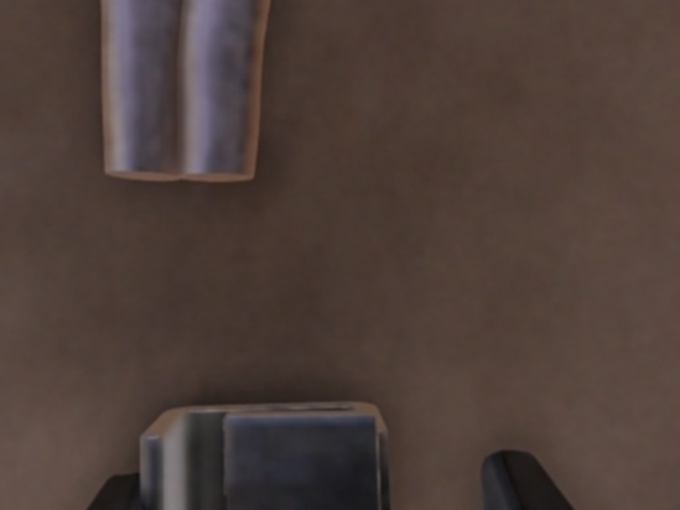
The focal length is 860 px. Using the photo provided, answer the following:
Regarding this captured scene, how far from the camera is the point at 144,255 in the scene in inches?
4.47

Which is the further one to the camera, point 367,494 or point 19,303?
point 19,303

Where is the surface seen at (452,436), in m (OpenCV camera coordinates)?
(0.015, 0.024, 0.116)

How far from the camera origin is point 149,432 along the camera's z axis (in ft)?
0.301

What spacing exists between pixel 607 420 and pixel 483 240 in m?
0.029

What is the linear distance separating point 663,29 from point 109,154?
0.079 m

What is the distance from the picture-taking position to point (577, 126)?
0.116 m

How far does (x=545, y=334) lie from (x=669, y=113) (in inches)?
1.35

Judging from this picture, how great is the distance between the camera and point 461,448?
117mm

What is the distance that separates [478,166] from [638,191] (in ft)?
0.071

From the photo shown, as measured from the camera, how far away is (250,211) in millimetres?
114

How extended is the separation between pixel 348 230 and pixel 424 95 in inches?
0.82

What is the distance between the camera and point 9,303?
11.3 centimetres

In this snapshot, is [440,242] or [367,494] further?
[440,242]

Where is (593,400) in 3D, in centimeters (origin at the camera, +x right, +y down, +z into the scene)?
(3.4, 1.9, 11.7)

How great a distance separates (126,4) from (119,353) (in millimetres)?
53

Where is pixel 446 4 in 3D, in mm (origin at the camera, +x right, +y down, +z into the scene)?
(14, -34, 114)

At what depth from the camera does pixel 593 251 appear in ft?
0.382

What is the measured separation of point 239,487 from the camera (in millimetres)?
90

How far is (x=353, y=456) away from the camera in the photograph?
0.293 feet
